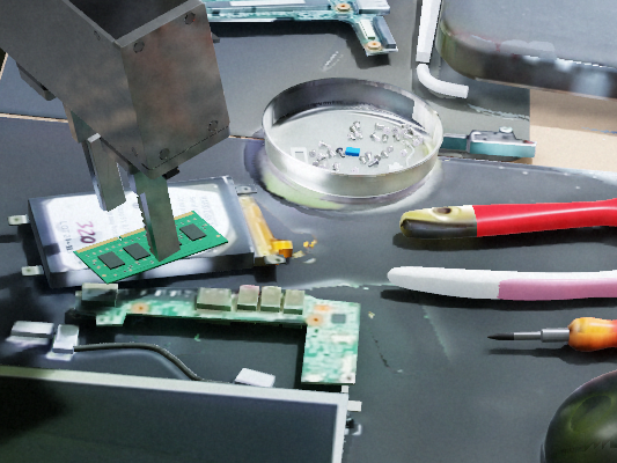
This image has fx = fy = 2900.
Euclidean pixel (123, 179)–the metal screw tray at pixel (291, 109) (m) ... 0.10
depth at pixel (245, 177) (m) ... 1.44
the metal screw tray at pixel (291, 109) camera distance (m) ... 1.48
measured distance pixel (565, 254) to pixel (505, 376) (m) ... 0.11
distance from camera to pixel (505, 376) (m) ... 1.32
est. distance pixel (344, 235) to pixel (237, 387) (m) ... 0.14
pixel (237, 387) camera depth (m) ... 1.29
